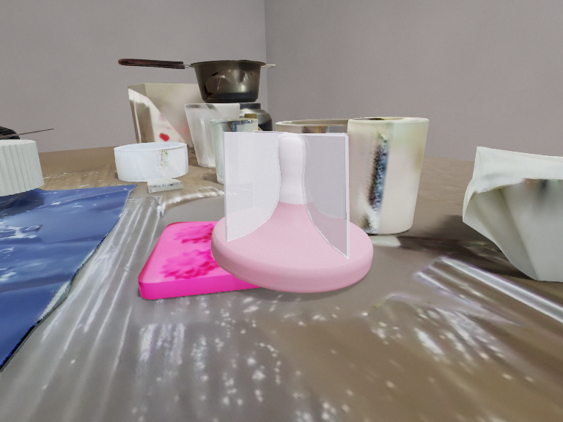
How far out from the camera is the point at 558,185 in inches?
5.68

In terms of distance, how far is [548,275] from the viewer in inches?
6.24

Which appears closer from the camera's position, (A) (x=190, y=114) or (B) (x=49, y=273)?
(B) (x=49, y=273)

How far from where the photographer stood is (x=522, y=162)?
0.16m

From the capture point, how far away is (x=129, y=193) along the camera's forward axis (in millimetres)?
332

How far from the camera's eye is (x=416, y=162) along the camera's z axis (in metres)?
0.21

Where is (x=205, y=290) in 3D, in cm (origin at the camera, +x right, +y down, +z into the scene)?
(-3.7, 3.9, 15.5)

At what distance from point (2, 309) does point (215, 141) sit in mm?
250

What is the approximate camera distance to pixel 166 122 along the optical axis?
65.0cm

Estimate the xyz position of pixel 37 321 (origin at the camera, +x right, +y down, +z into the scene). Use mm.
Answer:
(-104, 48, 136)

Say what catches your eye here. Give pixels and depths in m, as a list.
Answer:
- pink disc translucent fins (261, 243): 0.157 m
- bright pink block (171, 261): 0.170 m
- white round mold (130, 160): 0.386 m
- white wedge (158, 184): 0.342 m
- metal pot (219, 78): 0.542 m

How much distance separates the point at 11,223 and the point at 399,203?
0.978 ft

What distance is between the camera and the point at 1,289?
0.516 ft

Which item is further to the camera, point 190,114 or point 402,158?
point 190,114

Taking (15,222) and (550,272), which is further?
(15,222)

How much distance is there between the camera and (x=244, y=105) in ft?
1.88

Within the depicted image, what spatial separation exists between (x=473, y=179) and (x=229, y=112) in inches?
13.43

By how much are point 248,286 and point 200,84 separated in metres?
0.51
